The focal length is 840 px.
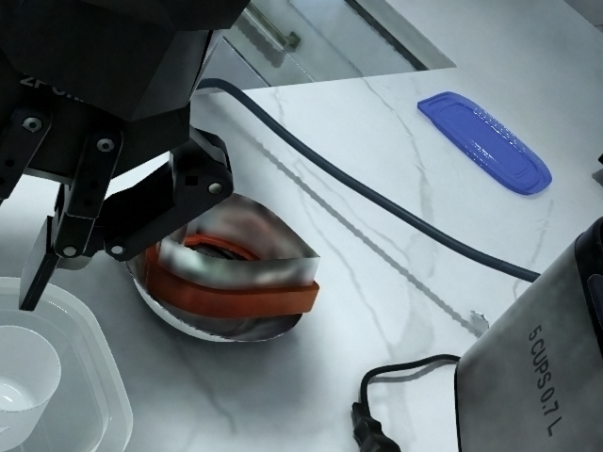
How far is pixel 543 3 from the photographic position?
60.68 inches

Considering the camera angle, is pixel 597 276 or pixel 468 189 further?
pixel 468 189

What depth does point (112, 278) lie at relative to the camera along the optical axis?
0.53 m

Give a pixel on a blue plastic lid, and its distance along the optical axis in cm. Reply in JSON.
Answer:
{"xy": [480, 134], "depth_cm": 95.7}

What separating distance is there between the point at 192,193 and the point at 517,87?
0.92 m

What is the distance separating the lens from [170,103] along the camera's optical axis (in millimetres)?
267

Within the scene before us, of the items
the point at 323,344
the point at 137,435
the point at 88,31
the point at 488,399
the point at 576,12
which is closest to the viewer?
the point at 88,31

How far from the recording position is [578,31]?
1.52 m

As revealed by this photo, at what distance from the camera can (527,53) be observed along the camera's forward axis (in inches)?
50.48

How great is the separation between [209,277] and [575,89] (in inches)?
36.50

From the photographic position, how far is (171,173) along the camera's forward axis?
1.089 feet

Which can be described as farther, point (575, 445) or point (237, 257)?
point (237, 257)

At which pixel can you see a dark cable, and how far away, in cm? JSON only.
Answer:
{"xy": [341, 175], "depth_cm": 67.5}

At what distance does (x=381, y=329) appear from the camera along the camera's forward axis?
628 mm

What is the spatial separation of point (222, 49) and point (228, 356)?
91.4cm

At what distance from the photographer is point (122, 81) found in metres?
0.25

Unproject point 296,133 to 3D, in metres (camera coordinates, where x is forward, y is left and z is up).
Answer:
(0.771, 0.005, 0.085)

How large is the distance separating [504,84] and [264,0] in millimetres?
399

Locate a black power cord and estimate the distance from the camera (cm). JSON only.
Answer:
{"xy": [364, 420], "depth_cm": 52.8}

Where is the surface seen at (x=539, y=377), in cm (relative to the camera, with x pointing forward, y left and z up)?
(28.8, -8.1, -5.2)
